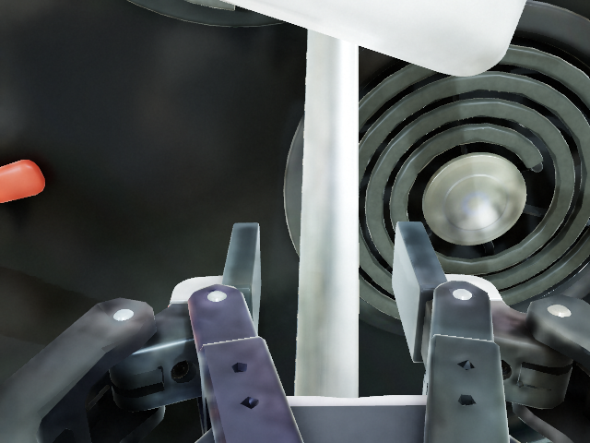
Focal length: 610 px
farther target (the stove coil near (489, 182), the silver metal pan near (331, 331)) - The stove coil.
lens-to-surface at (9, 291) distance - 33 centimeters.
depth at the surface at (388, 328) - 33 centimeters.
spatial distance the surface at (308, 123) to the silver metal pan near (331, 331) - 8 centimeters.
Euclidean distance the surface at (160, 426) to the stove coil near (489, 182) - 24 centimeters.
